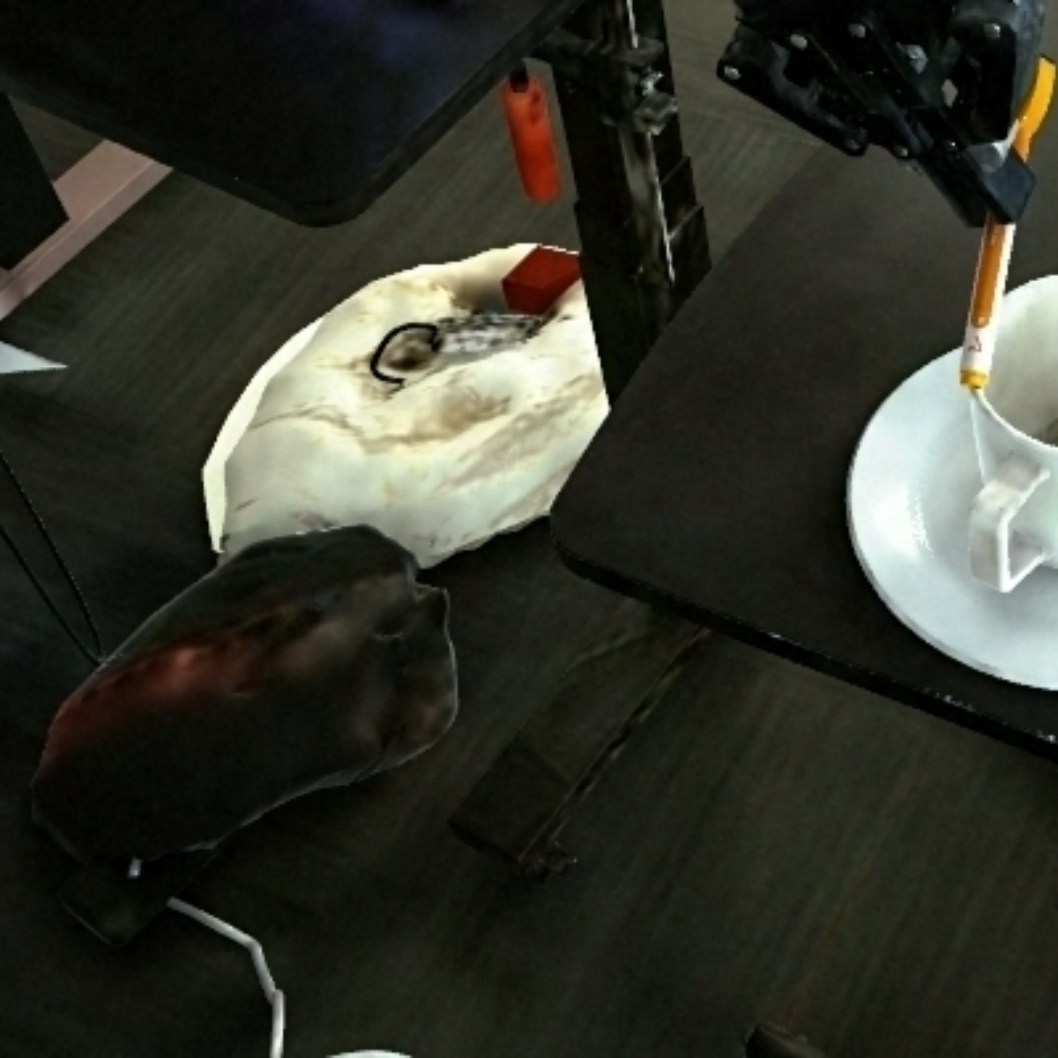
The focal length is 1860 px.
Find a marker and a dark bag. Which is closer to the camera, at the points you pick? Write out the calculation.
Marker: at (977, 371), depth: about 64.4 cm
Dark bag: at (363, 667), depth: about 144.1 cm
Compare the depths: 64.4 < 144.1
Closer: marker
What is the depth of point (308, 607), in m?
1.502
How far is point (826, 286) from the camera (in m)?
0.866
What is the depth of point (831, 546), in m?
0.776
